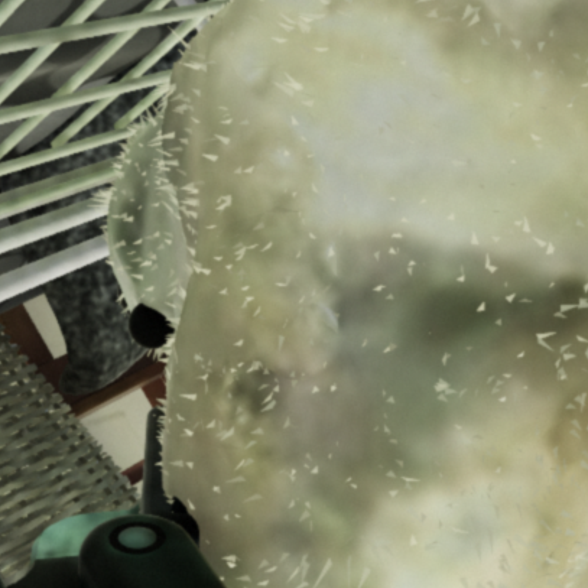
The range from the camera to the cream plush animal at (376, 237) is 11.7 cm.
The estimated distance from the cream plush animal at (376, 237) to the spot at pixel (324, 224) is 0.6 cm.
Relative to the camera, the spot at pixel (324, 224) sits at a depth of 11.9 cm.
The distance of the spot at pixel (97, 559) from the spot at pixel (295, 525) is about 2.1 cm.
The distance from the camera to the spot at pixel (10, 348) exceeds that to the spot at pixel (97, 559) by 56.7 cm.
